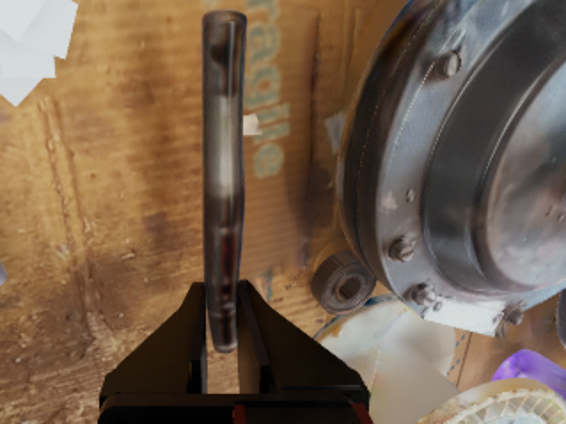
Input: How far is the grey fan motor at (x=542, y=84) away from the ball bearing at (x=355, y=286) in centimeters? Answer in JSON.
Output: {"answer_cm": 13.8}
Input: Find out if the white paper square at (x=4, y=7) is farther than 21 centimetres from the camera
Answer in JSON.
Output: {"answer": false}
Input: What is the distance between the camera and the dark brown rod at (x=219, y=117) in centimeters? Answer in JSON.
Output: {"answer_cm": 16.1}
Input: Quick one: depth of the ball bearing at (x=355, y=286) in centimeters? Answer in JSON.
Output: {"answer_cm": 29.1}
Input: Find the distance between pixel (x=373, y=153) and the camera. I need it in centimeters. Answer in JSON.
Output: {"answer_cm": 20.3}
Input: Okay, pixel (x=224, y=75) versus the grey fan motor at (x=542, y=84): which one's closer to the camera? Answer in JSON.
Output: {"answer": "pixel (x=224, y=75)"}
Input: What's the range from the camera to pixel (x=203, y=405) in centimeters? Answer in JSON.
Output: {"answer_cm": 11.3}
